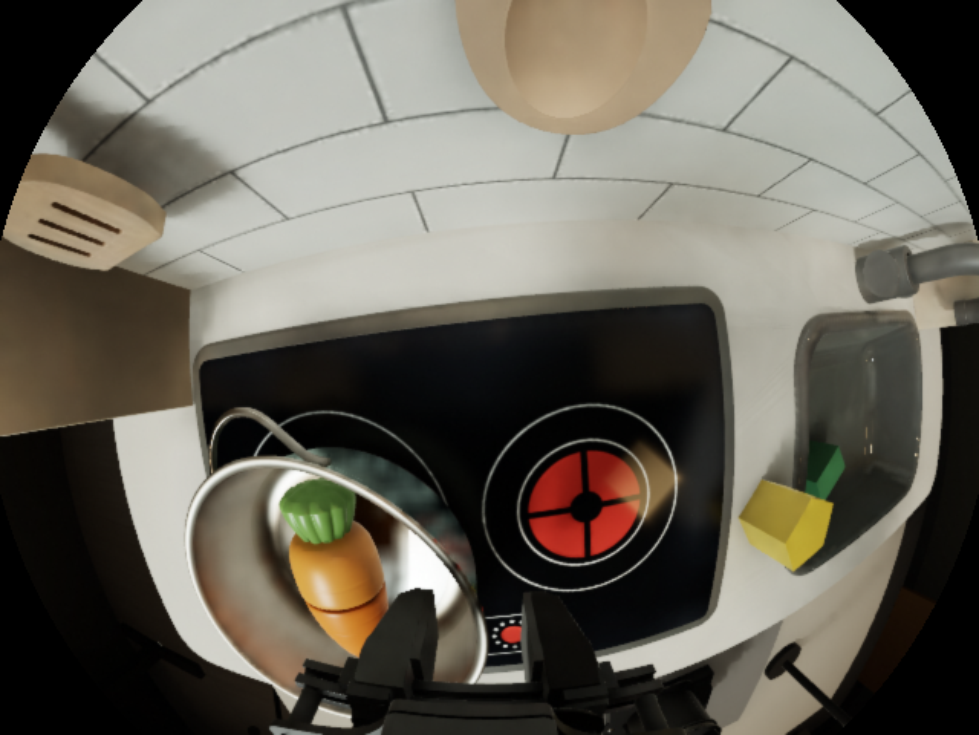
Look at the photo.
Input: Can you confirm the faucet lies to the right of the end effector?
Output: Yep.
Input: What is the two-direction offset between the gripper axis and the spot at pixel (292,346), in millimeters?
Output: Left: 85 mm, up: 92 mm.
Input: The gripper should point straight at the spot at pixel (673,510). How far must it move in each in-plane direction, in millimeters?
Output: Right: 91 mm, up: 15 mm.
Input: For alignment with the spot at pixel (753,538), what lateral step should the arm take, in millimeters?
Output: Right: 146 mm.
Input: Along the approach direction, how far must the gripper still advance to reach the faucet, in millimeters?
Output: 39 mm.
